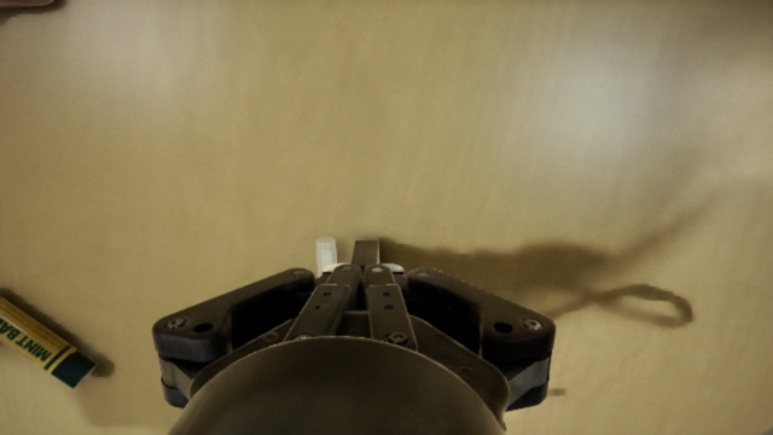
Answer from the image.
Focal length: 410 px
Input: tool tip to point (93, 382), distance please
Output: ~0.184 meters
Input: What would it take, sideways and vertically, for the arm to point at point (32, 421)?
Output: left: 0.209 meters, down: 0.110 meters
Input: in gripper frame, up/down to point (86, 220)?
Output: up: 0.019 meters
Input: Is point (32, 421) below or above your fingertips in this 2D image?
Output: below
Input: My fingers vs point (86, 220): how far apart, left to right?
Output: left: 0.147 meters
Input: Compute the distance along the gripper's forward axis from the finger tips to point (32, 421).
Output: ~0.007 meters
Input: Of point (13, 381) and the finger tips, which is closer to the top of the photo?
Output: the finger tips
